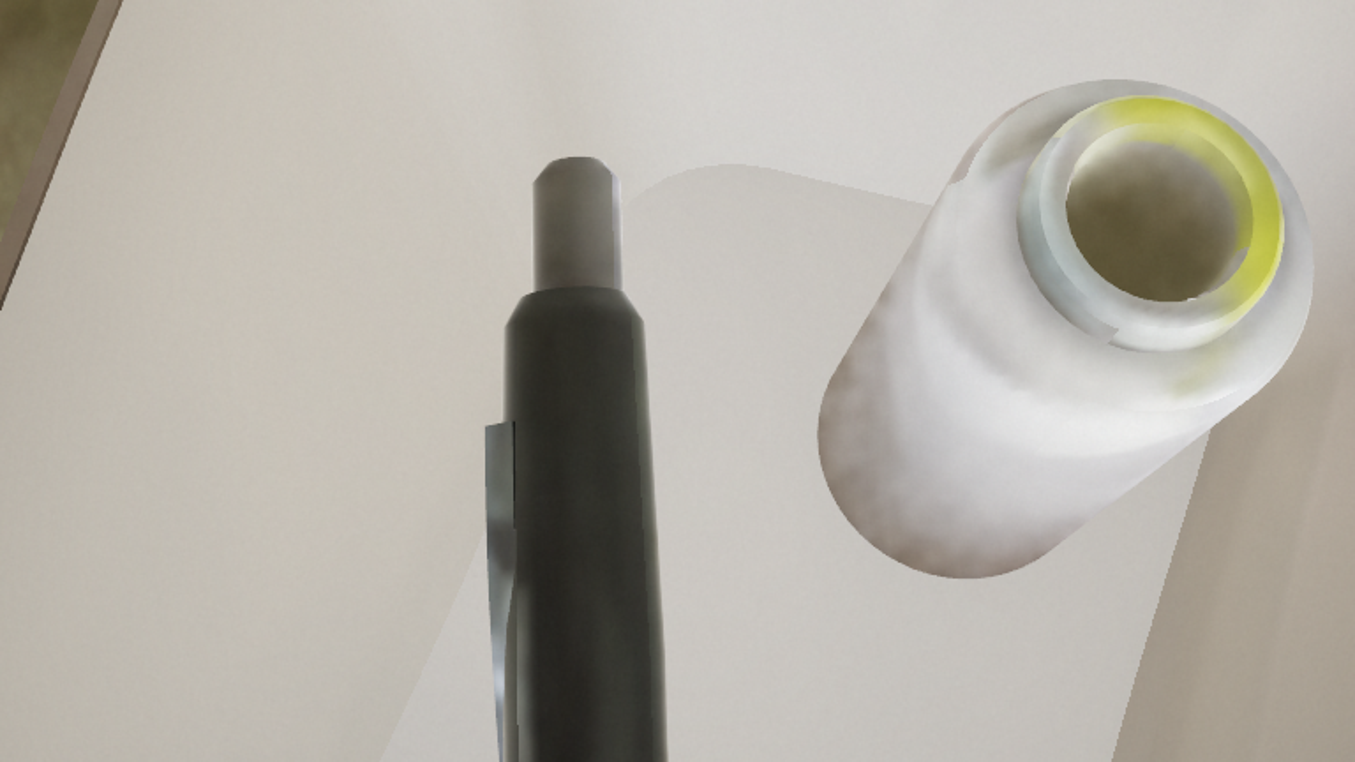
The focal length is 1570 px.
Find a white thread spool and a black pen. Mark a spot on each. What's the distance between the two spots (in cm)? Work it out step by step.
White thread spool: pixel (969, 417), depth: about 17.7 cm
Black pen: pixel (591, 678), depth: about 11.1 cm
Gap in the image plane: about 4.3 cm
Depth gap = 17.7 - 11.1 = 6.6 cm
Distance = sqrt(gap in the image plane^2 + depth gap^2) = sqrt(4.3^2 + 6.6^2) = 7.9 cm
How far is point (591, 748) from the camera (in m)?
0.110
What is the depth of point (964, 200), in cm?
16.2
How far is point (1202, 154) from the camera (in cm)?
15.7
